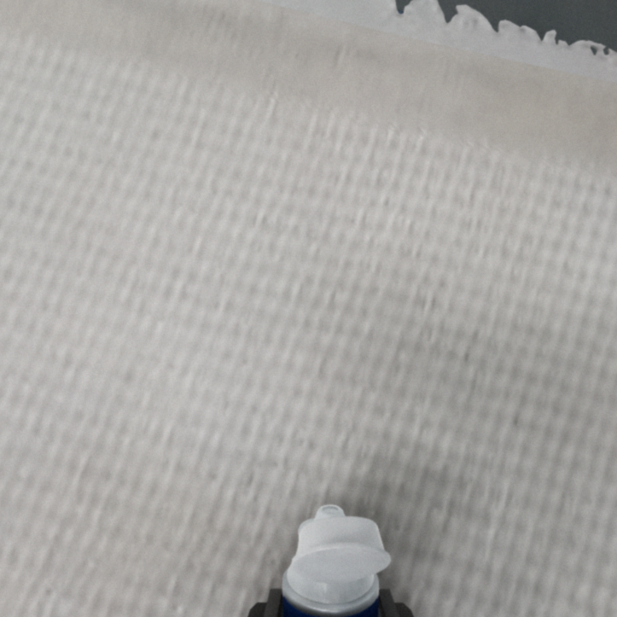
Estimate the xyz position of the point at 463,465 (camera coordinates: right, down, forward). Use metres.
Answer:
(0.075, 0.076, 0.179)

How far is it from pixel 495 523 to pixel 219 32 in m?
0.295

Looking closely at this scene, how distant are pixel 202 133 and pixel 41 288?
11.6 cm

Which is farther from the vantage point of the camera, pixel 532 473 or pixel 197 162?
pixel 197 162

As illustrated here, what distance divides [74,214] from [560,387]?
263 millimetres

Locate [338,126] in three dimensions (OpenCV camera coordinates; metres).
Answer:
(0.017, -0.098, 0.210)

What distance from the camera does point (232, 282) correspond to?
19.8cm

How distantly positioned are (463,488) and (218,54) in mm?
262

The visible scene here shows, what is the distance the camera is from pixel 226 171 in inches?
8.18

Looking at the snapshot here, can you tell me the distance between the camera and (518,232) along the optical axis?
0.198 m

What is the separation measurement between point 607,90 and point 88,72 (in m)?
0.285

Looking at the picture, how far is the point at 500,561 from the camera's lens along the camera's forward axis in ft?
0.562

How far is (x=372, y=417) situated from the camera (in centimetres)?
18.4

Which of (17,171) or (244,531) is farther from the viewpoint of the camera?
(17,171)

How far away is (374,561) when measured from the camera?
0.113 meters

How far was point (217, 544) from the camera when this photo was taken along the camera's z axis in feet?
0.579

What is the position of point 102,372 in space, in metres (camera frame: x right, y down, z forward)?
(-0.102, 0.032, 0.192)

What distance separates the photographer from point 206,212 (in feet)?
0.670

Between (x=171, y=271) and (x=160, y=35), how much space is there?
13.6cm

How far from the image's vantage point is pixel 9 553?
0.586 ft
